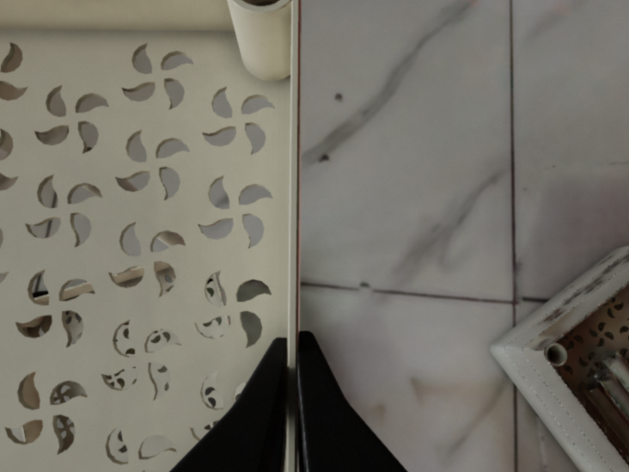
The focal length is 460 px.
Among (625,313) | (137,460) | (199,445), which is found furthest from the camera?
(625,313)

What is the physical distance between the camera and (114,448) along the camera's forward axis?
412 millimetres

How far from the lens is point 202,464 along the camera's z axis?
0.06 metres

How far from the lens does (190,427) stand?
12.6cm

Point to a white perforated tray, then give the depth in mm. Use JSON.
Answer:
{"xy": [248, 38], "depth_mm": 121}

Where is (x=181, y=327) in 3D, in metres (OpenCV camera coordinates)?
(-0.038, 0.026, 0.130)

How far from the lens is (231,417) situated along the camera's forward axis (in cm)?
7.6

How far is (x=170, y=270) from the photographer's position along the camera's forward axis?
44.8cm

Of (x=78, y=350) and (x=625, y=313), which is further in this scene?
(x=625, y=313)

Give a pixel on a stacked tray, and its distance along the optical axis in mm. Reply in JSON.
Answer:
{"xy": [516, 357], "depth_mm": 427}

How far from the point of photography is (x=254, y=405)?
80mm

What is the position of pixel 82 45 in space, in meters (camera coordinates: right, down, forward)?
(-0.073, -0.060, 0.142)

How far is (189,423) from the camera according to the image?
0.412 ft

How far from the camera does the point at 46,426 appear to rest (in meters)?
0.12

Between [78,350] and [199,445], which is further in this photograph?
[78,350]

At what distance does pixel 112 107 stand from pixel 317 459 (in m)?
0.12

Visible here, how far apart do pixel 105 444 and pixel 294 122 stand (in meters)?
0.10

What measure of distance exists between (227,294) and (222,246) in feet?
0.05

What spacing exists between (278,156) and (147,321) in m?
0.06
